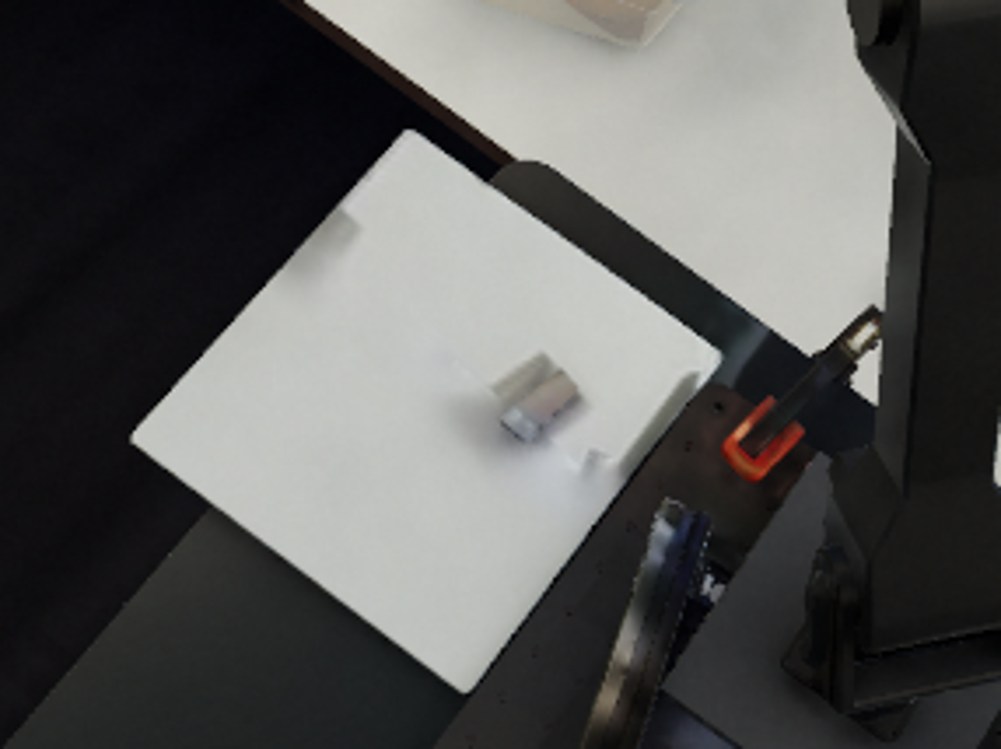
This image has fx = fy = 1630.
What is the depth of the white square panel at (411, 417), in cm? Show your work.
Physical span ≈ 21.4 cm
Opposite edges: (297, 568), (554, 231)
Span in pixels = √((554 − 297)² + (568 − 231)²) = 424 px
Depth = focal length × physical span / span in pixels = 1630 × 21.4 / 424 = 82.3 cm
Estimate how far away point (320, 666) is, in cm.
77.1
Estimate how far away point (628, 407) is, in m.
0.831
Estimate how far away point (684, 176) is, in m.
1.045
